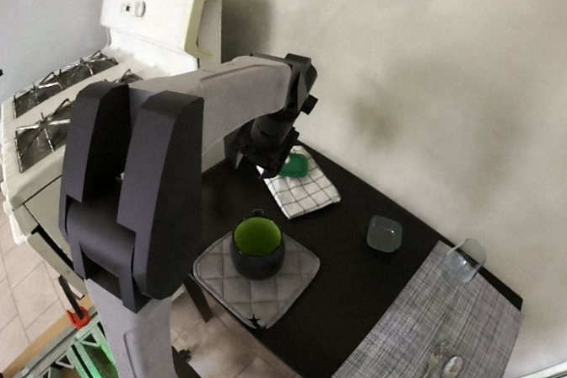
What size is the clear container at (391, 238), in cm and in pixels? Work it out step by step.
True size ≈ 8.2 cm
Edge pixels: (368, 230), (401, 238)
Size in pixels = √((401 - 368)² + (238 - 230)²) = 34 px
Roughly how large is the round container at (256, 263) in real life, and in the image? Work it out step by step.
True size ≈ 11.4 cm
Edge pixels: (235, 226), (280, 270)
Size in pixels = √((280 - 235)² + (270 - 226)²) = 63 px
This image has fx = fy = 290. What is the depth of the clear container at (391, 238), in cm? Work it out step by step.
Distance = focal length · true size / size in pixels = 290 · 8.2 / 34 = 69.9 cm
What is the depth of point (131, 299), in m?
0.150
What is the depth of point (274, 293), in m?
0.542
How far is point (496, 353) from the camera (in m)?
0.508
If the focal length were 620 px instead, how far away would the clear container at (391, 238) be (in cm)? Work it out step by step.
Distance = focal length · true size / size in pixels = 620 · 8.2 / 34 = 149.5 cm
